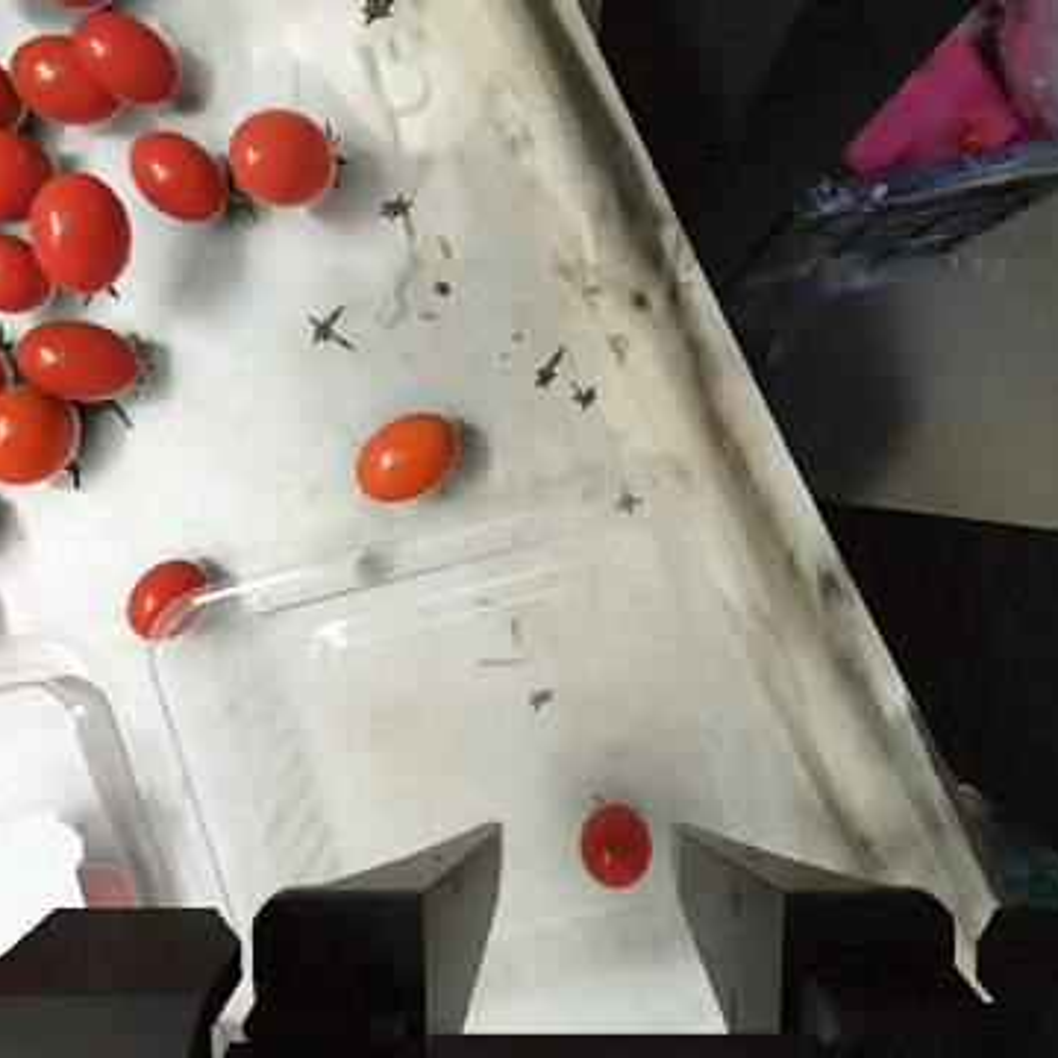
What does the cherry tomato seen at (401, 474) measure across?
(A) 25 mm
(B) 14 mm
(A) 25 mm

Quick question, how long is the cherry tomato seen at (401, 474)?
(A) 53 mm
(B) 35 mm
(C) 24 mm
(B) 35 mm

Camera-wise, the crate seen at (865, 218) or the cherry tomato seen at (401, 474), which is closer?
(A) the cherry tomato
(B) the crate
(A) the cherry tomato

